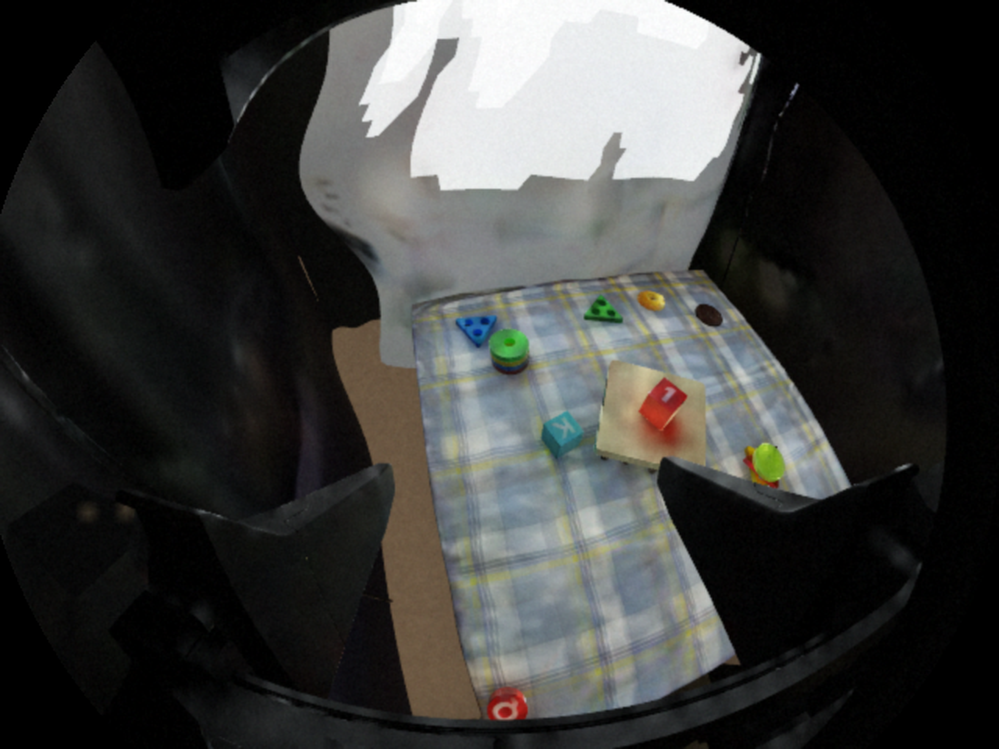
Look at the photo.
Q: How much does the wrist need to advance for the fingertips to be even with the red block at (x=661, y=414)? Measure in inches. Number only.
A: 7.2
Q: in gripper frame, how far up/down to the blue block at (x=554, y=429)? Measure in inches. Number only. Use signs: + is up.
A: -2.8
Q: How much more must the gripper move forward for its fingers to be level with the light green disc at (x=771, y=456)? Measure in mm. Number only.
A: 182
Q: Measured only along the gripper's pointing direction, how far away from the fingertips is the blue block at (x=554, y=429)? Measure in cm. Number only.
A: 21.6
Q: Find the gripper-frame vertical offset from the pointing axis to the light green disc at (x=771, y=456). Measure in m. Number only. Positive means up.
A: -0.103
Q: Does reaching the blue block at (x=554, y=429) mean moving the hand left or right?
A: right
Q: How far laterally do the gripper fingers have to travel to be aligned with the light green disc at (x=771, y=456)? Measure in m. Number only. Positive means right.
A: 0.294
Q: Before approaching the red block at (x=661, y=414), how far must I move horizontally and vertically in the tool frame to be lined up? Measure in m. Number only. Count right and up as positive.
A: [0.136, -0.046]
